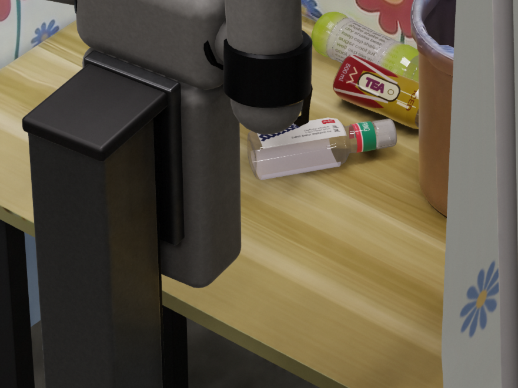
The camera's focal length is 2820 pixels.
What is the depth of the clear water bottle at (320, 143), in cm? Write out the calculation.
Physical size: about 20.2 cm
Edge pixels: (248, 156), (396, 131)
Apparent size = sqrt((396 - 248)^2 + (156 - 131)^2) = 150 px
Depth = focal length * physical size / apparent size = 2820 * 20.2 / 150 = 379.8 cm
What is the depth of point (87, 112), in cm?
305.4
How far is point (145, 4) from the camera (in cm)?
307.1
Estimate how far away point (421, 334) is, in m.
3.50
